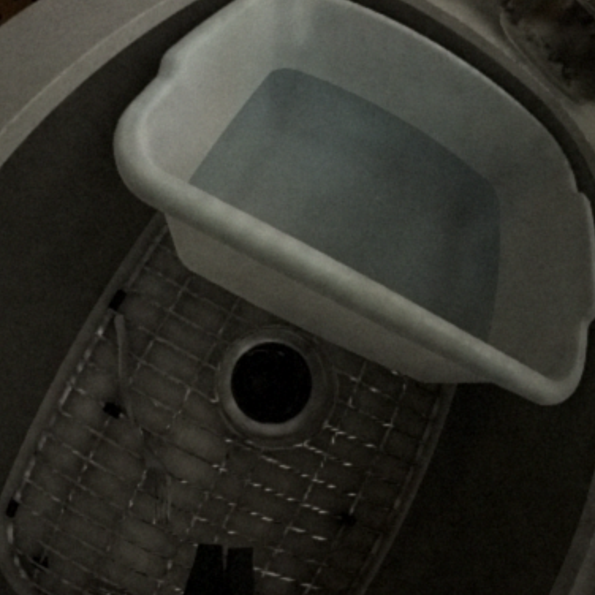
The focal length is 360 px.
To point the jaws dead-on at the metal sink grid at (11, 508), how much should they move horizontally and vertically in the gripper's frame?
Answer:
Left: 9 inches and down: 4 inches.
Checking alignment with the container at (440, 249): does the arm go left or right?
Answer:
Right.
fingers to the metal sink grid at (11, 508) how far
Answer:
12 inches.
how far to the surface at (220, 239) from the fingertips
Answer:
6 inches.
